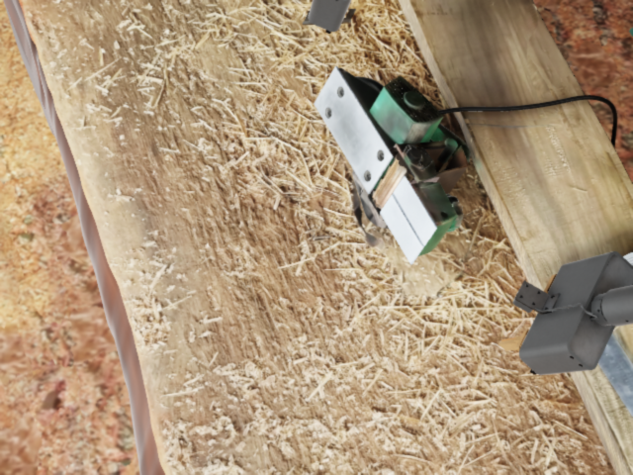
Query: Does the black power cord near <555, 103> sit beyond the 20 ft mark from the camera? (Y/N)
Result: N
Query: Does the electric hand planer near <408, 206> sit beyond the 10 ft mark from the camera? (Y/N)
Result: N
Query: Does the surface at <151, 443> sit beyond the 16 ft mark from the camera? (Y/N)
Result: N
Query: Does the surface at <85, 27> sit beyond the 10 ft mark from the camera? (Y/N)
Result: N
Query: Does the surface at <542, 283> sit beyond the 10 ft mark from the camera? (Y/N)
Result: N
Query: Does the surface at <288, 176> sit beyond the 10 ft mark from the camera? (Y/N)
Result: N
